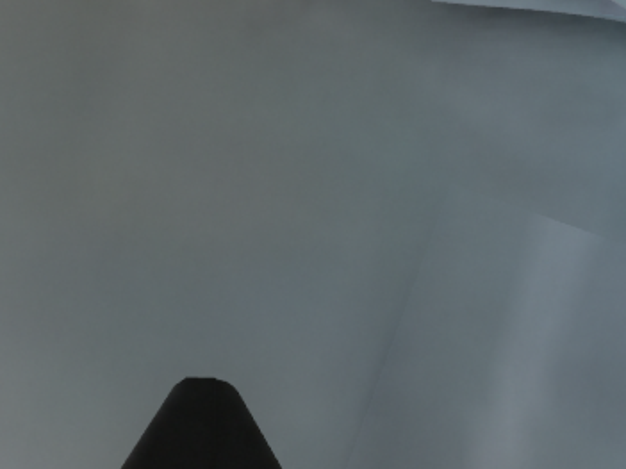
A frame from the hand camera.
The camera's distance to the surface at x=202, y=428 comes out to 74mm.
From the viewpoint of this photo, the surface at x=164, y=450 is 70mm away.
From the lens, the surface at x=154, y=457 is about 69mm away.
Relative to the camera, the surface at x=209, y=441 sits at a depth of 72mm.
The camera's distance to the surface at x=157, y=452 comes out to 70mm.
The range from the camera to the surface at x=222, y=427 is 75mm.
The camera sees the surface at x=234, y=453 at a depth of 70mm.
